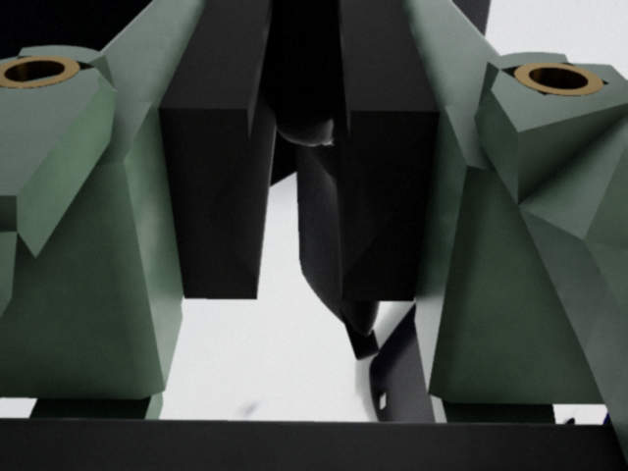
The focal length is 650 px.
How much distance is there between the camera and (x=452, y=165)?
0.049 metres

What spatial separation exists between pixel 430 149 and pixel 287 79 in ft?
0.124

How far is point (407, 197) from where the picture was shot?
60 mm

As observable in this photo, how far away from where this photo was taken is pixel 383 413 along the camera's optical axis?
414 millimetres

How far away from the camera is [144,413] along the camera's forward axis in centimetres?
5.7

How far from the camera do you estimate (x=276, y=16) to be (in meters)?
0.086

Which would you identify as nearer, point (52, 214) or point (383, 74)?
point (52, 214)

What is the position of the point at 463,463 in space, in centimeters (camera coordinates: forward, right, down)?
(2.6, 0.6, 0.9)

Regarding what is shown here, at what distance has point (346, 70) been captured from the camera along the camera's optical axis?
6.2cm

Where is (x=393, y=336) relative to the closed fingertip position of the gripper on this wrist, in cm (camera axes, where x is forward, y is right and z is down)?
(28.2, 4.8, 8.8)

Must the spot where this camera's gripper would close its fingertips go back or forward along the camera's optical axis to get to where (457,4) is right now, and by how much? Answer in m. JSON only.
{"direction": "forward", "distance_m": 0.167}

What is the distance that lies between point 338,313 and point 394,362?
0.230 m

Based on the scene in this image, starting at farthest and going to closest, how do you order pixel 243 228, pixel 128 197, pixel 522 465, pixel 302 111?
1. pixel 302 111
2. pixel 243 228
3. pixel 128 197
4. pixel 522 465

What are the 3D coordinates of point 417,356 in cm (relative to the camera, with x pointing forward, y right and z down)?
(40.6, 6.5, 7.6)

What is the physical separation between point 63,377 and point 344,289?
28 millimetres

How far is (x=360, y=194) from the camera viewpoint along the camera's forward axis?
2.80 inches

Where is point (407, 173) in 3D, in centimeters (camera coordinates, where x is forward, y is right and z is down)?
(5.8, 0.8, -0.6)

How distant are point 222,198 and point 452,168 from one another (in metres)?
0.026

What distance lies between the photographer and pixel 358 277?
0.065m

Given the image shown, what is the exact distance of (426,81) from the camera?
60 mm

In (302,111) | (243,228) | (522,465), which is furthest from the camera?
(302,111)

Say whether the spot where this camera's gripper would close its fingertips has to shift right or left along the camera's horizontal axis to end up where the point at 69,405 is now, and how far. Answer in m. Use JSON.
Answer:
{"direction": "left", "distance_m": 0.021}

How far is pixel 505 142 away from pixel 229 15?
4.5 cm

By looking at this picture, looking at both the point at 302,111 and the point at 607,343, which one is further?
the point at 302,111

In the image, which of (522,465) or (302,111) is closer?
(522,465)

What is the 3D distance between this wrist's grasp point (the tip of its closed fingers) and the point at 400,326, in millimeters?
299
